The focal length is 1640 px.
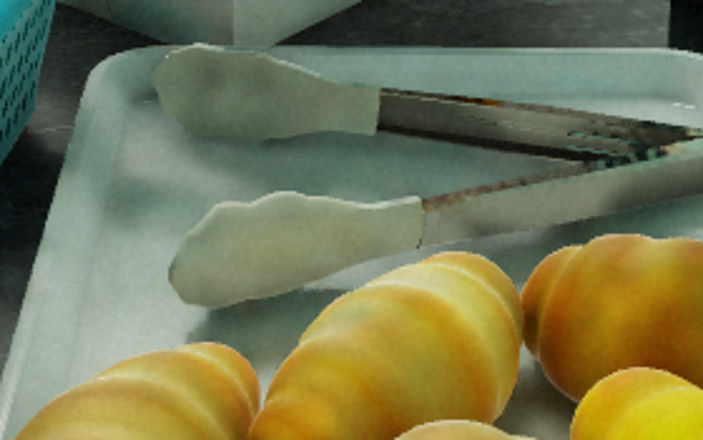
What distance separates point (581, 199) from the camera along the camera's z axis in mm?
585

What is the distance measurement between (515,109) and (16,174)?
0.632 ft

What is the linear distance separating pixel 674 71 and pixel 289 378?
0.995 feet

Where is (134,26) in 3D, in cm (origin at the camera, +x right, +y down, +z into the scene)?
(-9.9, -8.8, 74.2)

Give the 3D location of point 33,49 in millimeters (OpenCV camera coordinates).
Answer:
(-122, -65, 624)

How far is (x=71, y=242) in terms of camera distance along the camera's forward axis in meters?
0.558

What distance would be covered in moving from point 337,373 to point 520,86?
27.6 cm

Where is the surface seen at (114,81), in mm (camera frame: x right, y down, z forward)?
(-97, -56, 669)

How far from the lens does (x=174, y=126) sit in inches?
25.94

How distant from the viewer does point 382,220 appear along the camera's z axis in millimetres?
550

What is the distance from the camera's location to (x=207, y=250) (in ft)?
1.705

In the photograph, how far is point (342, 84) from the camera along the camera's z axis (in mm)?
630

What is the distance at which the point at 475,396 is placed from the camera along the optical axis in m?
0.452

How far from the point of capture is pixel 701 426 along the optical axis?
0.420 metres

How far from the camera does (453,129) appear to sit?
639mm
